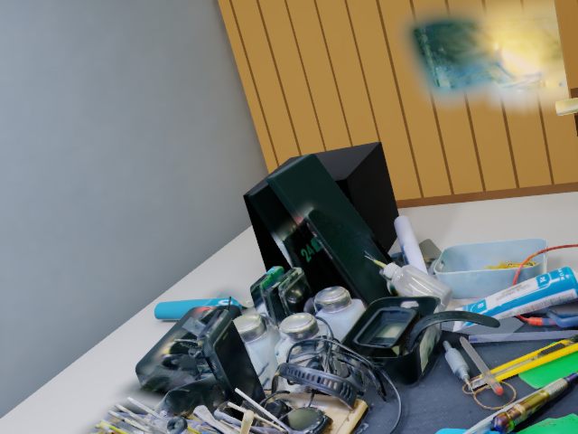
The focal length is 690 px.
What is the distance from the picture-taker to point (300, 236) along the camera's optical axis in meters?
0.88

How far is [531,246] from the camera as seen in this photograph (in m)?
0.88

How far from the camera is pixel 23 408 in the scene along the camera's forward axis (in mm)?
916

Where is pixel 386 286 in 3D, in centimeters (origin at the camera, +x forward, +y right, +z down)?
(89.2, 12.7, 9.0)

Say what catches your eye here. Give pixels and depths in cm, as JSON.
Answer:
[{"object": "translucent strip", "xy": [493, 337], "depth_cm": 73.9}]

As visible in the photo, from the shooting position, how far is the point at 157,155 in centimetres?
121.5

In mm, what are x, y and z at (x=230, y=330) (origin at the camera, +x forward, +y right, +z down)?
(679, -58, 112)

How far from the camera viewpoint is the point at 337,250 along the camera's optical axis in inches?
34.25

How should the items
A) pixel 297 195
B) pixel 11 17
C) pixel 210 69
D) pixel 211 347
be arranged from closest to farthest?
pixel 211 347 → pixel 297 195 → pixel 11 17 → pixel 210 69

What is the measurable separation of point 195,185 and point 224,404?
0.69 meters

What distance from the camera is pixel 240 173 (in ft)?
4.66

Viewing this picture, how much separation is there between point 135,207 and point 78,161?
0.450 feet

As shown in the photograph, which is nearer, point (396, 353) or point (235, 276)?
point (396, 353)

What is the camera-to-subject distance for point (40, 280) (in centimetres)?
98.7

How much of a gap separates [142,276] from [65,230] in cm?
17.4

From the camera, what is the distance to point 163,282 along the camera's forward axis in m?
1.20

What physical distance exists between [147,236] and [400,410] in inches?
25.29

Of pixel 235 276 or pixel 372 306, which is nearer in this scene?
pixel 372 306
